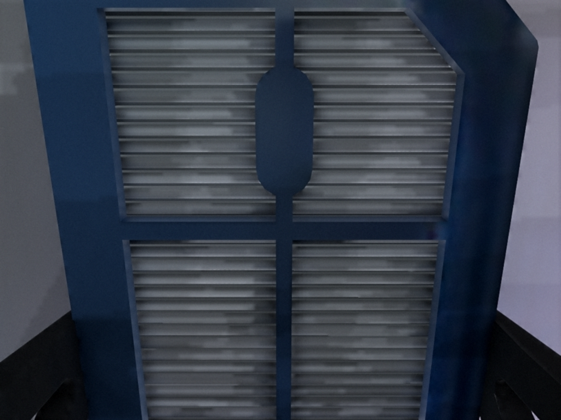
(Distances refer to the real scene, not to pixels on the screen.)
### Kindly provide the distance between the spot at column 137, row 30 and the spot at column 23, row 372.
62 mm.

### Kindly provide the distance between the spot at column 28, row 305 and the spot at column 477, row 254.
177 mm.

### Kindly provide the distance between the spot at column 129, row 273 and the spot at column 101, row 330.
14 mm.

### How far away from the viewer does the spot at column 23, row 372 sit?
71 mm.

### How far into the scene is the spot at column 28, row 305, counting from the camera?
181 mm.

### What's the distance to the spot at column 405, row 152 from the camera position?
82 mm.

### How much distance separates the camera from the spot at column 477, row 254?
84 mm.

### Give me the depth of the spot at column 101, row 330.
88 mm.

